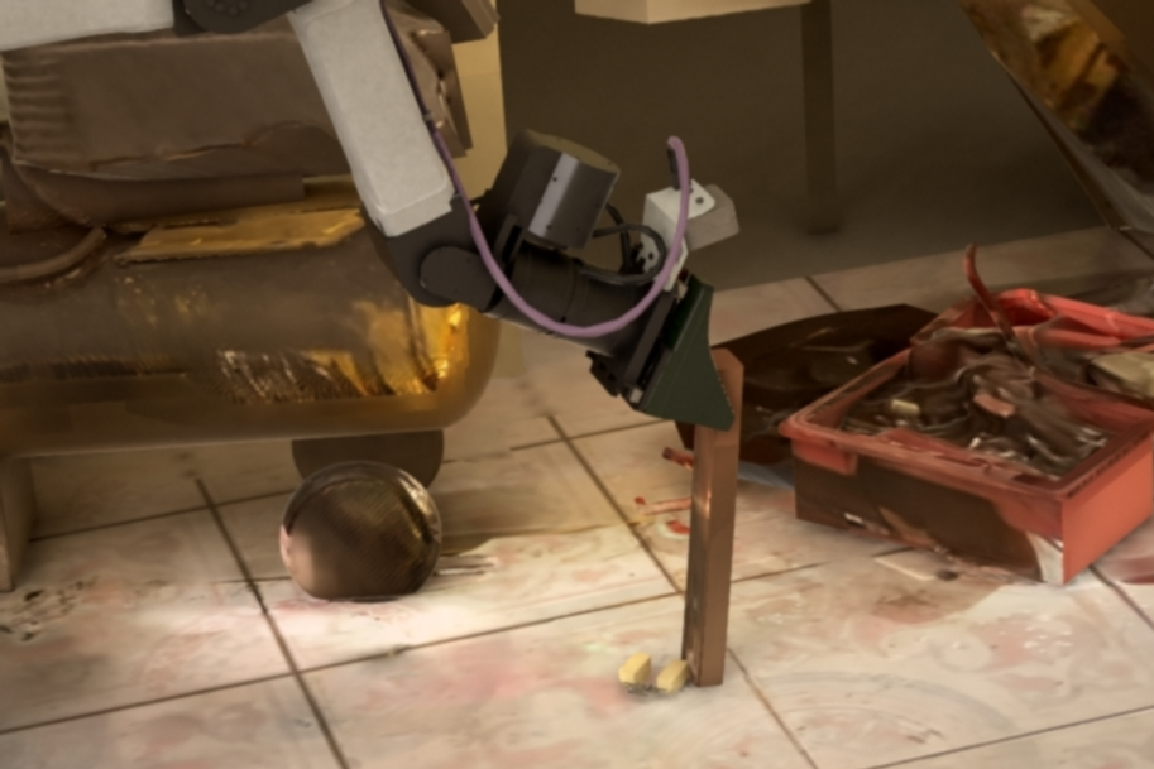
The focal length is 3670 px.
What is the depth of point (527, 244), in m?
2.478
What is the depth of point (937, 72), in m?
3.800
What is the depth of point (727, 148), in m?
3.638
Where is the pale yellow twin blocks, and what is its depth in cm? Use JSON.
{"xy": [633, 676], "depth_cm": 265.8}
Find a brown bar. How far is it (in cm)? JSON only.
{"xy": [723, 494], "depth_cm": 260.0}
